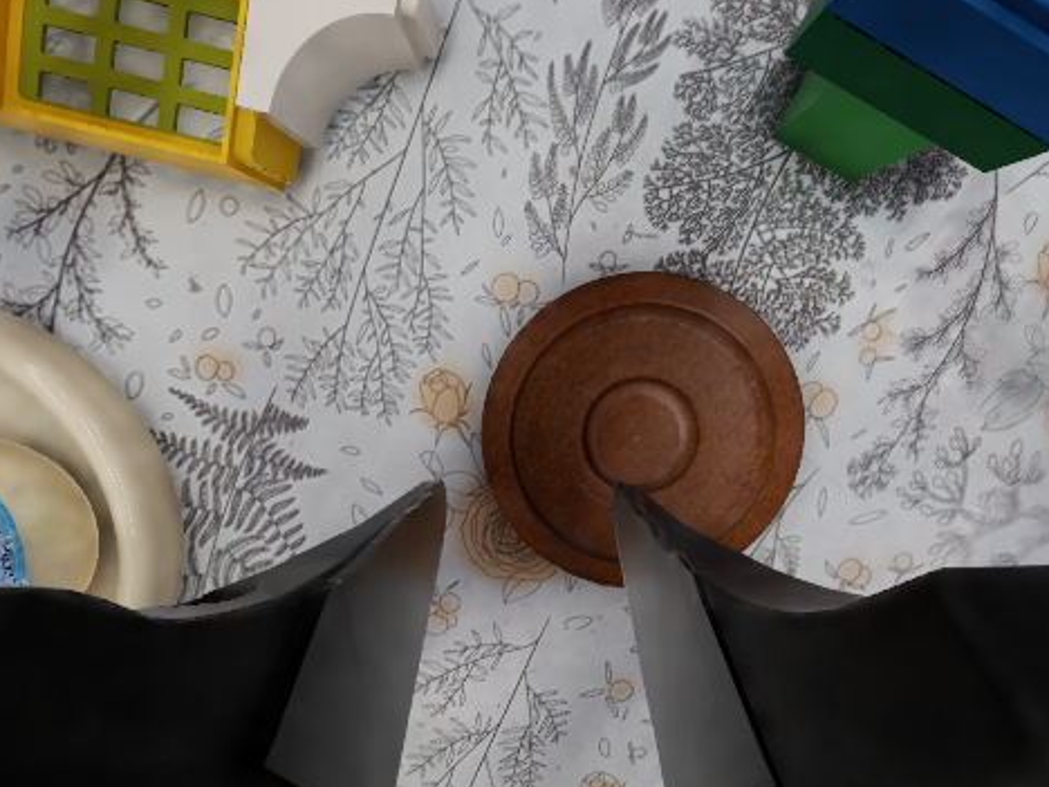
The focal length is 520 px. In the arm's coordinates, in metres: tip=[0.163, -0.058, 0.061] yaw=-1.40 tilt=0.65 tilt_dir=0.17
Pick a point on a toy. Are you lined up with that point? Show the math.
Toy: pixel (301, 7)
Where the gripper would land if lowered vertically: (532, 445)
Offset right in the image ≈ -0.057 m
Offset up in the image ≈ 0.125 m
Image right, in the arm's axes = (cos(yaw), sin(yaw)) = (cos(-1.40), sin(-1.40)) = (0.170, -0.985)
Image up, in the arm's axes = (-sin(yaw), cos(yaw)) = (0.985, 0.170)
Move = offset right × image right + offset up × image up = -0.057 × (0.170, -0.985) + 0.125 × (0.985, 0.170) = (0.113, 0.077) m
Target = tip + move = (0.163, -0.058) + (0.113, 0.077) = (0.276, 0.019) m
Length of the move = √(0.113² + 0.077²) = 0.137 m
Lined up (within 0.02 m)? 0.137 ≥ 0.02, so no
